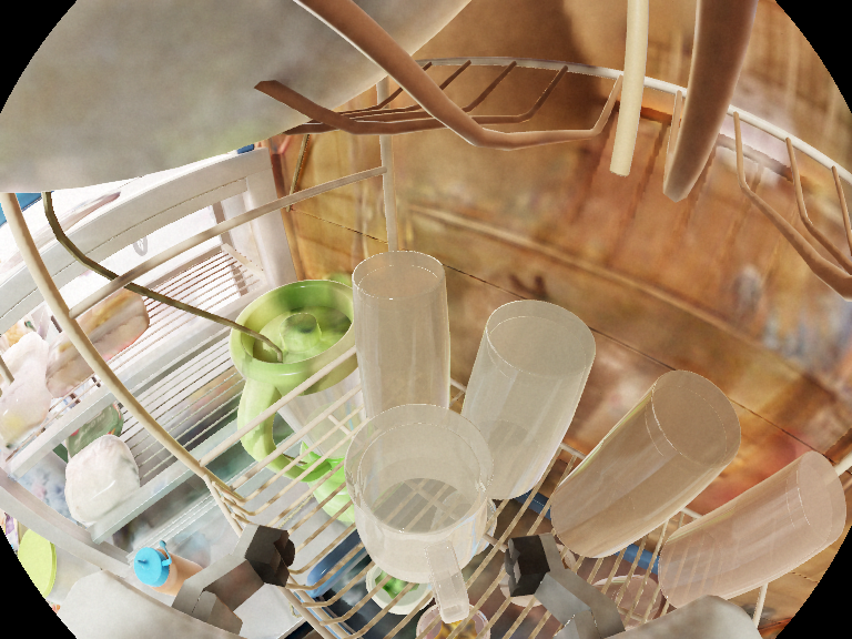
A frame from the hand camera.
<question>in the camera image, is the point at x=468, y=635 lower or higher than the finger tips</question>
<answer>Lower.</answer>
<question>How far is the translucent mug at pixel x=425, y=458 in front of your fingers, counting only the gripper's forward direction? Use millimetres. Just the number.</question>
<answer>35</answer>
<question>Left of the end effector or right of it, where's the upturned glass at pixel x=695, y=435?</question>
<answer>right</answer>
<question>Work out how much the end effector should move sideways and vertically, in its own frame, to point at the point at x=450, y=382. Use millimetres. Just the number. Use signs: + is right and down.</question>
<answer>+33, +38</answer>
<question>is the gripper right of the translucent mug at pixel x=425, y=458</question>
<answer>No.</answer>
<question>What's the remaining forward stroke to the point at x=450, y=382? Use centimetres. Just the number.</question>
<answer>19.4</answer>
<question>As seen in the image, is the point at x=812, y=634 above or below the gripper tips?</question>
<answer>Below.</answer>
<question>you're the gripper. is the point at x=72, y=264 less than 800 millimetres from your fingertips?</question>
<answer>Yes.</answer>
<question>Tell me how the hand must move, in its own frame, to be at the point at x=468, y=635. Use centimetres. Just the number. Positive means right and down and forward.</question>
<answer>+4.2, +16.8, +1.6</answer>
